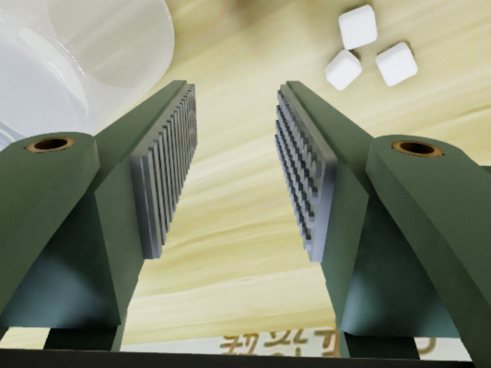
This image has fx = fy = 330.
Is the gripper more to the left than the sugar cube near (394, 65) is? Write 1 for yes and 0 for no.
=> 1
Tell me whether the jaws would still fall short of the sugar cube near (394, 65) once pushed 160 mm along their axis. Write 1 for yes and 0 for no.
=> 0
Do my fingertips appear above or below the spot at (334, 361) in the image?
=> Above
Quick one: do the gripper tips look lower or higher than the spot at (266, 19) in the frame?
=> Lower
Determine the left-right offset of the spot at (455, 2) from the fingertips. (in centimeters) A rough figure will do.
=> Right 11 cm
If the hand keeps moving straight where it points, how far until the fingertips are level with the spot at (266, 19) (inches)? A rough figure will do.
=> 4 in
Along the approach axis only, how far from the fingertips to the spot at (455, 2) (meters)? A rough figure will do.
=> 0.07 m
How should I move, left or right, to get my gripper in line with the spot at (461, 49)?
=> Right
